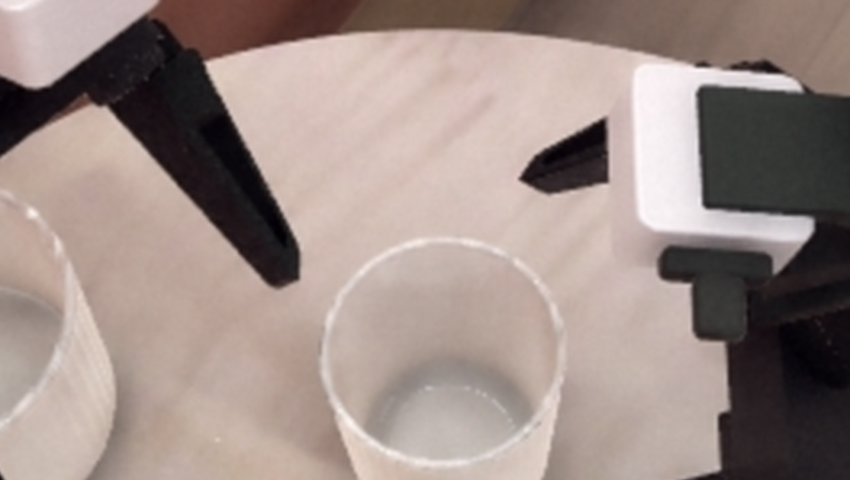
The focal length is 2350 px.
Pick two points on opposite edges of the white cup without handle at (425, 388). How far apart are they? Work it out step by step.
Physical size ≈ 6.9 cm
Edges: (325, 388), (560, 388)
Size in pixels = 560 − 325 = 235 px
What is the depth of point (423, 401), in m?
0.790
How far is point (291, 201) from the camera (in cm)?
82.7
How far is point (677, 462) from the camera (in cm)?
78.9
